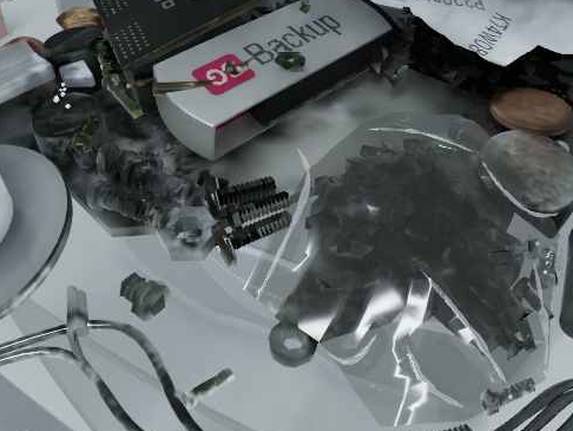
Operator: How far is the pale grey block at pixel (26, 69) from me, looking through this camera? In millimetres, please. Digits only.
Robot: 92
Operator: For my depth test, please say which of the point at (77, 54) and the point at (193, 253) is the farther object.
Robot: point at (77, 54)
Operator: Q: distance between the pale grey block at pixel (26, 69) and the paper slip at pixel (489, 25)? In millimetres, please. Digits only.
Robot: 95
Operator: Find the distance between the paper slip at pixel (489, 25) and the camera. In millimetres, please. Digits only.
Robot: 87
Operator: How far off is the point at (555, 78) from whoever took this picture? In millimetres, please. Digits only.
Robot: 91
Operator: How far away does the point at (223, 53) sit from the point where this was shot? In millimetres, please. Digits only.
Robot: 92
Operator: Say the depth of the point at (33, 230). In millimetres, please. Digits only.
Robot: 73
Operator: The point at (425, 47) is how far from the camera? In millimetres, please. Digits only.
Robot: 106
